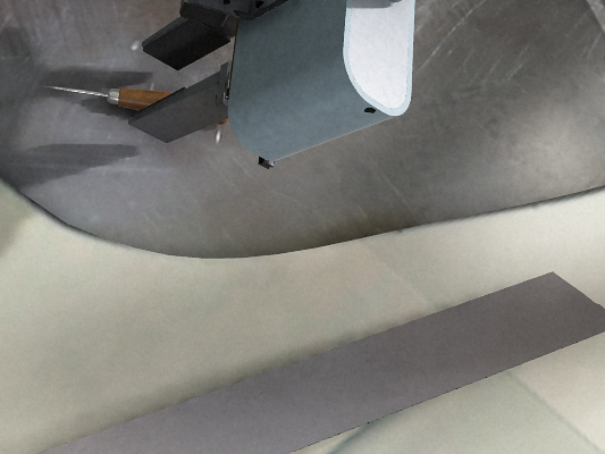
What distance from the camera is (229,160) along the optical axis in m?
0.62

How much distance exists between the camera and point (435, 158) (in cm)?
64.5

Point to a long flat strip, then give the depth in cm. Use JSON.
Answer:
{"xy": [482, 352], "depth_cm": 58.5}

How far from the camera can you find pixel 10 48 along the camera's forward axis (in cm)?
61.8

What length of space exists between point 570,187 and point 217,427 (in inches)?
11.38

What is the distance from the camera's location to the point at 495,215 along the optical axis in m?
0.62

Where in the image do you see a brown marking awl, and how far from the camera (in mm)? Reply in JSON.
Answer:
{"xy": [135, 102], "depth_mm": 607}

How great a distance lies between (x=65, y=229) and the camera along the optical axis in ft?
1.88

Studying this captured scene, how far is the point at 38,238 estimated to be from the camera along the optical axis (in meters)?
0.57

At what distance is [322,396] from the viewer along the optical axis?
556mm

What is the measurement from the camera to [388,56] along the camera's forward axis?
0.47 m

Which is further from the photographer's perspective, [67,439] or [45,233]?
[45,233]

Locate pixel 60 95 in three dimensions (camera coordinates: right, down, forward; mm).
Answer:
(-151, -82, 612)

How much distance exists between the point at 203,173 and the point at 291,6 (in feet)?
0.51

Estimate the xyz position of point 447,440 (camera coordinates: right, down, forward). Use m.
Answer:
(0.084, 0.123, 0.563)

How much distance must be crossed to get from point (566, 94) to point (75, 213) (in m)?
0.35

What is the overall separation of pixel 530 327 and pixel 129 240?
0.25 meters

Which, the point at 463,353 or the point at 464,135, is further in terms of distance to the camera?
the point at 464,135

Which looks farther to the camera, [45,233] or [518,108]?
[518,108]
